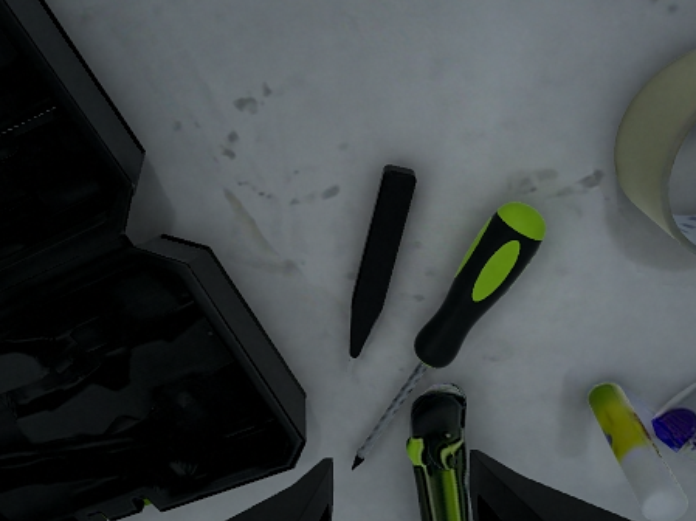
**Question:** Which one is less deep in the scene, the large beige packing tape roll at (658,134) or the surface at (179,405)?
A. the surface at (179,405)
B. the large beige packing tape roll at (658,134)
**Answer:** B

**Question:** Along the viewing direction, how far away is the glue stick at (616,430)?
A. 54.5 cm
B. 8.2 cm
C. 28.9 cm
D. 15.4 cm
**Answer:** C

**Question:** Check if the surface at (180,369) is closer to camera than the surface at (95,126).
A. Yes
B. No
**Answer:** B

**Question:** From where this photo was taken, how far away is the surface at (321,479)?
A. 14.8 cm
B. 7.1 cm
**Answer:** A

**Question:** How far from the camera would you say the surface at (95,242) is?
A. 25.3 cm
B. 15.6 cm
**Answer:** A

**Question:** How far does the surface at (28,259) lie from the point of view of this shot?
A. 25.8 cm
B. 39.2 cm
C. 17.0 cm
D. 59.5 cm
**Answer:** A

